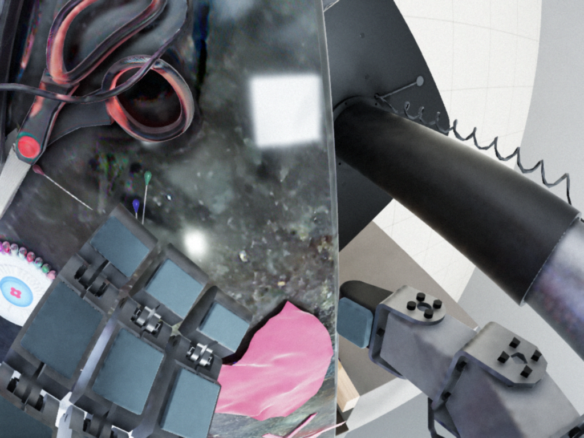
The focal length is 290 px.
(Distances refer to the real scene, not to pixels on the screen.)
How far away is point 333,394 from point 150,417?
0.402 m

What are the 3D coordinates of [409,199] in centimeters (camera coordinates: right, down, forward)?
(19.6, -3.2, 45.4)

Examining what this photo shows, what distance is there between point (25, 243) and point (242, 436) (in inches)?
18.16

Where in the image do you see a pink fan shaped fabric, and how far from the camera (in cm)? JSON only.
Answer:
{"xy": [294, 360], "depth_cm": 28.9}

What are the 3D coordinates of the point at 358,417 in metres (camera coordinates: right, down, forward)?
(0.237, 0.708, 0.842)

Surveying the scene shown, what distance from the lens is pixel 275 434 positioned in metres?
0.448

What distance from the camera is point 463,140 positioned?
484 mm

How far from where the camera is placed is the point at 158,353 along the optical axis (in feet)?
0.341

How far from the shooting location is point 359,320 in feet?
0.385

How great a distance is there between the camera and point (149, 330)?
11.4 centimetres

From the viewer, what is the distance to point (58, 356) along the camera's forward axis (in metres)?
0.069

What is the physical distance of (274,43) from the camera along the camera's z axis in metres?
0.126

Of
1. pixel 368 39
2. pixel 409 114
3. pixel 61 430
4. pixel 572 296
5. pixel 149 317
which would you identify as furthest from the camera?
pixel 409 114

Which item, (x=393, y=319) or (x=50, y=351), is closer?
(x=50, y=351)

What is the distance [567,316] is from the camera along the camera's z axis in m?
0.209

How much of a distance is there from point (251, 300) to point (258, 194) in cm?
9.1

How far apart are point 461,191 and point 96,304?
41.3cm

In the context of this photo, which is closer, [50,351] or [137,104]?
[50,351]

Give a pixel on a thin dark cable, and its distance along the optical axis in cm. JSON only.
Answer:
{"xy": [175, 37], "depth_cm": 10.3}
